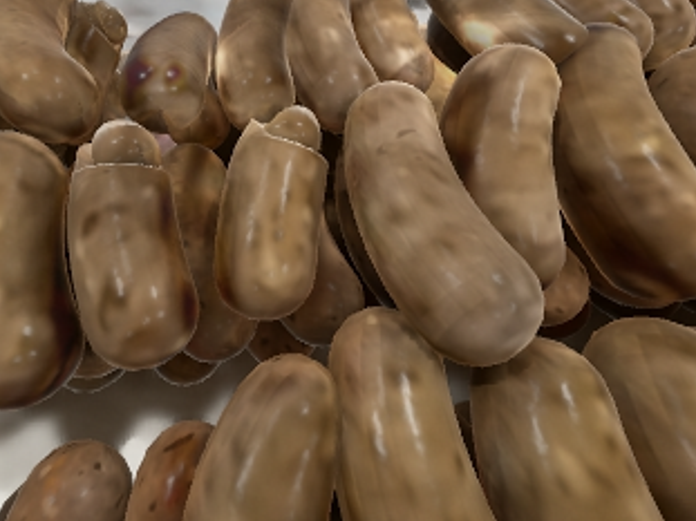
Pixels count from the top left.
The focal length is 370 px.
Any idea how far pixel (x=578, y=251) is from pixel (x=271, y=490) in m?
0.140
Ranking pixel (x=90, y=65) and pixel (x=486, y=403) by distance from the camera, which comes out farther?
pixel (x=90, y=65)
Depth reading at pixel (x=582, y=83) in m?
0.143
Find how much deeper pixel (x=578, y=251) is than pixel (x=48, y=468) in this image. [m]
0.070
Give the depth of pixel (x=271, y=490) relative to the camera. [m]
0.076
What's the as-the-crow-flies distance from pixel (x=582, y=83) to pixel (x=48, y=468) in m?
0.207
Is pixel (x=27, y=345) more distant from the camera than 0.04 m? Yes or no?
yes
